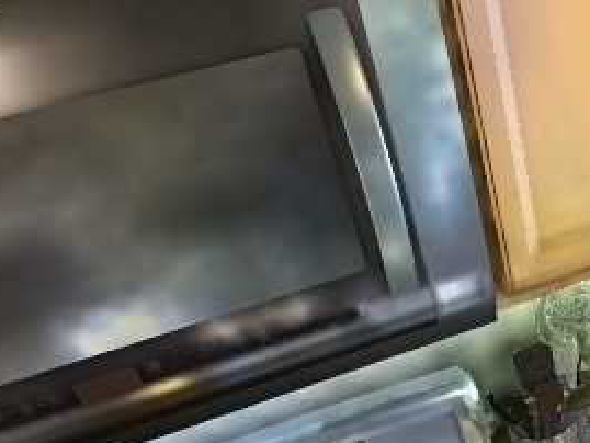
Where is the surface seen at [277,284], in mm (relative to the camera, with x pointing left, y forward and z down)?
(11, 575, 68)

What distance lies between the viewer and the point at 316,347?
1.958 ft

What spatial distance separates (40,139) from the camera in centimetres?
54.7

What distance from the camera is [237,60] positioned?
1.787ft

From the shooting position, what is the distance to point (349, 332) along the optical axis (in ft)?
1.950

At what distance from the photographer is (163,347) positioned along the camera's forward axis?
1.944 ft

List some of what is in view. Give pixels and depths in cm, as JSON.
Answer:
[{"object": "microwave door", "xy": [123, 176], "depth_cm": 55.4}]

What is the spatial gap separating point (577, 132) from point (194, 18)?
0.436 m

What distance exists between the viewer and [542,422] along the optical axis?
0.909 meters

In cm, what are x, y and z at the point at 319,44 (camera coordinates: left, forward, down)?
(-3.1, 52.8, -15.0)

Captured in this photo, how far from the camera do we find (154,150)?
1.804ft

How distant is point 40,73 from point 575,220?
1.896ft

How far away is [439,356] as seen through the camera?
1.029 m
